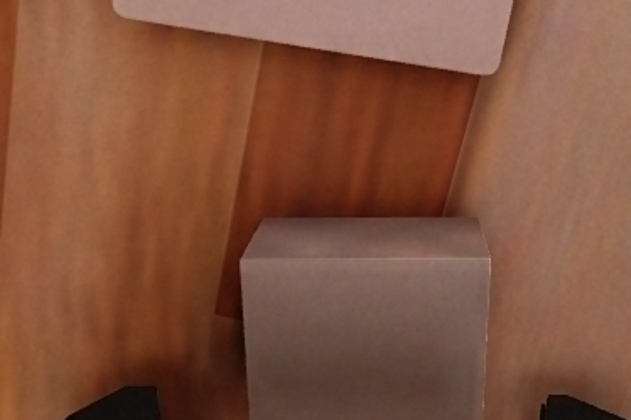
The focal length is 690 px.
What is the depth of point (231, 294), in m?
0.098
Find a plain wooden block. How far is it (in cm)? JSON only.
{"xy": [390, 387], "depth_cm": 8.3}
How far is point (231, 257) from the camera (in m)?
0.096
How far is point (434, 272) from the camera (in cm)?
7.9
